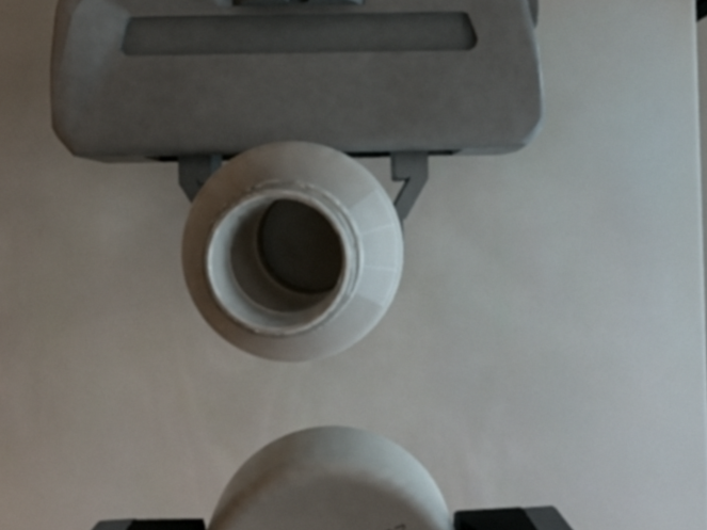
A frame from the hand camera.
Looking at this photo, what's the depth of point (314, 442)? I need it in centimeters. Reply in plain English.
Point (314, 442) sits about 8.0 cm away.
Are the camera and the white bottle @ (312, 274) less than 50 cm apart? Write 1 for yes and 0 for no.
1
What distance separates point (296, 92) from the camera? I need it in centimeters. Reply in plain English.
Around 20.9 cm.
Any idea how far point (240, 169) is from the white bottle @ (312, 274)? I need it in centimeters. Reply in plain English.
I'd say 15.0 cm.
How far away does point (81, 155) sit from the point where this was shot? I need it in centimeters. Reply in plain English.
The depth is 21.2 cm.
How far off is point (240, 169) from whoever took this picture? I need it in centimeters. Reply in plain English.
About 15.2 cm from the camera.
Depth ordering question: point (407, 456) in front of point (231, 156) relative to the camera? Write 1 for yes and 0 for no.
1
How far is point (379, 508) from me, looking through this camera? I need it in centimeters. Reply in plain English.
Somewhere near 7.5 cm.
